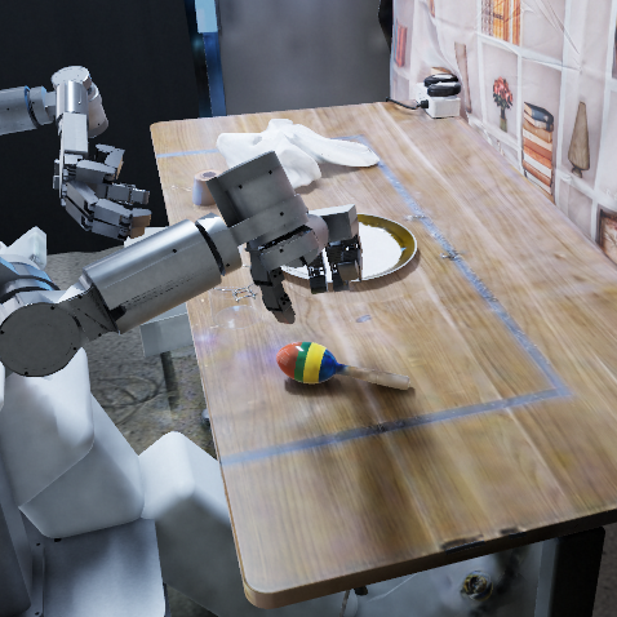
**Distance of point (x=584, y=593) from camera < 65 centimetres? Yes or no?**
No

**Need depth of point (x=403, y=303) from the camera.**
Roughly 147 centimetres

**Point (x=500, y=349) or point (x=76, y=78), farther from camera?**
Point (x=76, y=78)

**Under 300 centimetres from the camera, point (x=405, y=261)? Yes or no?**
Yes

